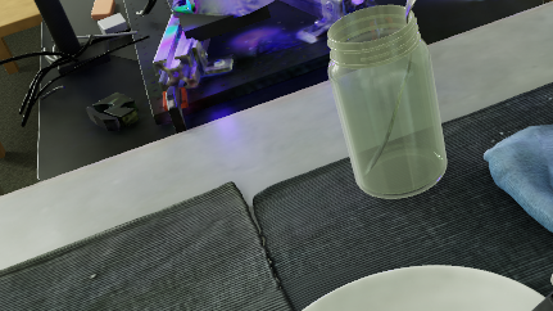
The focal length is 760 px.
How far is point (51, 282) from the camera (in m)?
0.625
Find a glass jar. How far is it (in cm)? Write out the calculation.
Location: (388, 64)
Edge pixels: (365, 9), (411, 195)
Span in the image = √((411 − 365)² + (195 − 9)²) = 192 px
Real span ≈ 14.5 cm
Depth = focal length × real span / span in the image = 760 × 14.5 / 192 = 57.4 cm
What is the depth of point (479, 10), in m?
0.896
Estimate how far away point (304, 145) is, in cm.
70.6
